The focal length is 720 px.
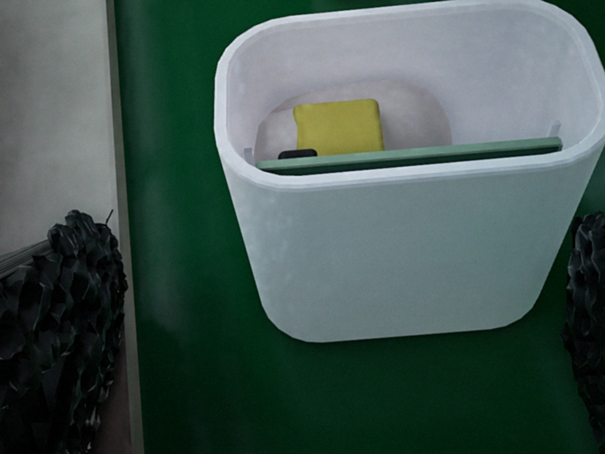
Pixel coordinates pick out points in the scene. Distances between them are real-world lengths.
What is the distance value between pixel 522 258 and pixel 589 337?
0.059ft

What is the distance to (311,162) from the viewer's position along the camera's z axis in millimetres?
81

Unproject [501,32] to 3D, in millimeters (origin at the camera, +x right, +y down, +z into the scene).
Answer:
(25, -25, 92)

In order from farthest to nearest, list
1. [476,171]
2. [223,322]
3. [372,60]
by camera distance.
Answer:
[223,322] > [372,60] > [476,171]

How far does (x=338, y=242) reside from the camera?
0.280 feet

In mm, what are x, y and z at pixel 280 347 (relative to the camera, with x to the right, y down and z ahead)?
(-3, 19, 112)

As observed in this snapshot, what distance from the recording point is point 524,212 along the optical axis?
82 mm

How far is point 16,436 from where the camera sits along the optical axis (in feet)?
0.273

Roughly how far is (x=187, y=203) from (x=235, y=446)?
4.5cm

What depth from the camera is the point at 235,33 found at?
15.1 cm

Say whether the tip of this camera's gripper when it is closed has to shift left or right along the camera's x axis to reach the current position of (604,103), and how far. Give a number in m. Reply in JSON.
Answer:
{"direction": "right", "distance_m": 0.027}

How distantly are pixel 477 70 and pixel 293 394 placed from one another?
0.177ft

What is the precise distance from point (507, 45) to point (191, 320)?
0.063 m

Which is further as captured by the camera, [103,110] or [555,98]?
[103,110]

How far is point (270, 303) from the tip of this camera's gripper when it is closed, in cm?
1.2

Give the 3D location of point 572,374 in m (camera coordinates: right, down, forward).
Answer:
(0.039, 0.022, 0.105)

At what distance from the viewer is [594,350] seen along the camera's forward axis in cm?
9.9

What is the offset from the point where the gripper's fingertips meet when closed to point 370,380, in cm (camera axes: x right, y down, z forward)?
(0.4, 1.8, 0.0)

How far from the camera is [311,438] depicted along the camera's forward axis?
0.104 m

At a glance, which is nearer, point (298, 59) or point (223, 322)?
point (298, 59)

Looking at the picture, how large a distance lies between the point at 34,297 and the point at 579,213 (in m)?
0.088

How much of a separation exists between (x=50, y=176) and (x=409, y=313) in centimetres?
6.8

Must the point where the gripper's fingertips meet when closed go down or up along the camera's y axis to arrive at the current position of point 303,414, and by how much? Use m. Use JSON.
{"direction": "down", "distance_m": 0.023}

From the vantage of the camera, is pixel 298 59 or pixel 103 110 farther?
pixel 103 110

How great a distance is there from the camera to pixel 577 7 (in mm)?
148

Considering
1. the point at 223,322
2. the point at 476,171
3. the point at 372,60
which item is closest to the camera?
the point at 476,171

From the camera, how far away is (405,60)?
0.095 m
